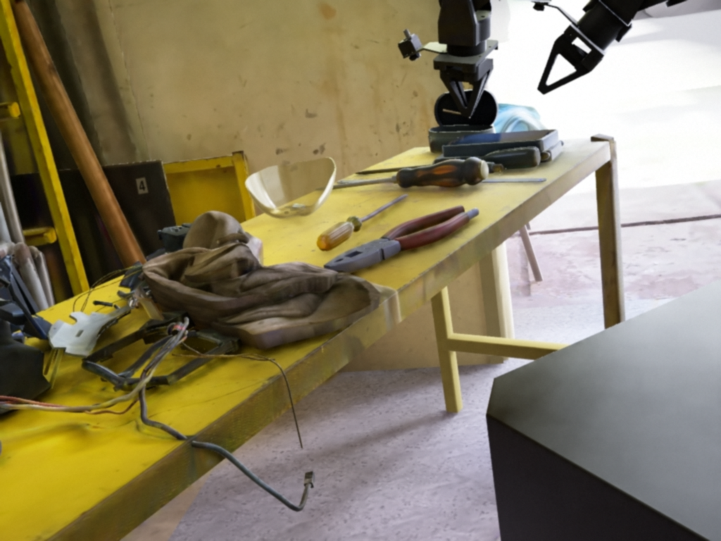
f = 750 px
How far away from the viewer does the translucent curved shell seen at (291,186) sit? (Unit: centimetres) 93.5 cm.
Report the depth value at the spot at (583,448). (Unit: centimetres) 74.8 cm.
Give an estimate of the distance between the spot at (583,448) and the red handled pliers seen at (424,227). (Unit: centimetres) 27.3 cm.
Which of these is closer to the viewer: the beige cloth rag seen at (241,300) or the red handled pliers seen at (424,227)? The beige cloth rag.
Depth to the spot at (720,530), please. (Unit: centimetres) 60.9 cm.
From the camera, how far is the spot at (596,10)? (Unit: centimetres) 103.1 cm.
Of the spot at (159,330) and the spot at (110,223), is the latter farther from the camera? Yes.
